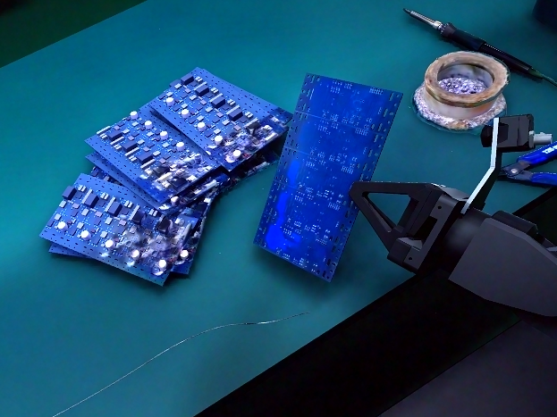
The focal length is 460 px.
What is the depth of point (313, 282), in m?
0.520
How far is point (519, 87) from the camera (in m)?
0.631
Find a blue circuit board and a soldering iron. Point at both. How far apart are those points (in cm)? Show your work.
Blue circuit board: at (343, 108), depth ~ 44.8 cm
Soldering iron: at (480, 45), depth ~ 66.6 cm
Gap in the image plane ~ 30.3 cm
Depth gap = 66.6 - 44.8 = 21.8 cm
Distance = sqrt(gap in the image plane**2 + depth gap**2) = sqrt(30.3**2 + 21.8**2) = 37.3 cm
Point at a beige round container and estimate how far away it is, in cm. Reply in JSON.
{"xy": [476, 65], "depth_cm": 61.2}
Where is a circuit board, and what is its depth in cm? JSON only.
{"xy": [234, 127], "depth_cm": 61.3}
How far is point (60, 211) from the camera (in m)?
0.603
